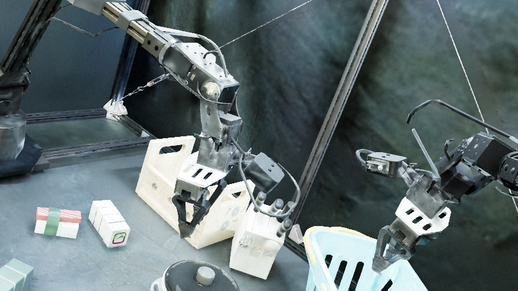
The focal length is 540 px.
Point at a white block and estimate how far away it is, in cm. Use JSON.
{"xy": [122, 229], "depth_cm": 93.6}
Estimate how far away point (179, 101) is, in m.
1.323
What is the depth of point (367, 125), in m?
1.007
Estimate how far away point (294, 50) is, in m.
1.101
